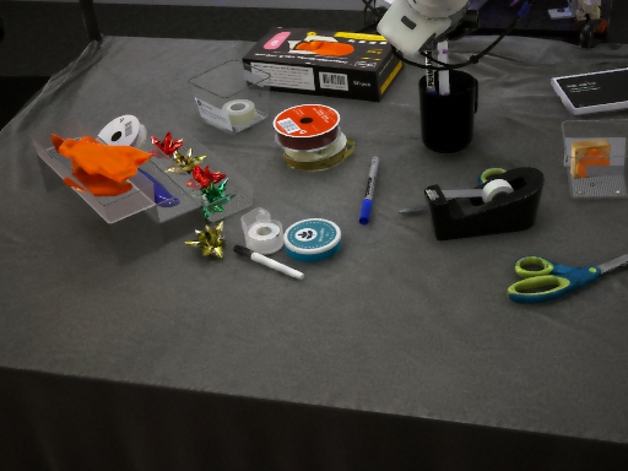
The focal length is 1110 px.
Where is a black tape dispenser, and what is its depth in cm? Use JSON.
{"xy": [481, 202], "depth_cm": 149.9}
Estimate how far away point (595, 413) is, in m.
1.20
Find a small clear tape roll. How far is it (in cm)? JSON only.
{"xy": [271, 238], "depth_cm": 149.3}
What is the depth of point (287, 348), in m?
1.33
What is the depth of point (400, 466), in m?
1.28
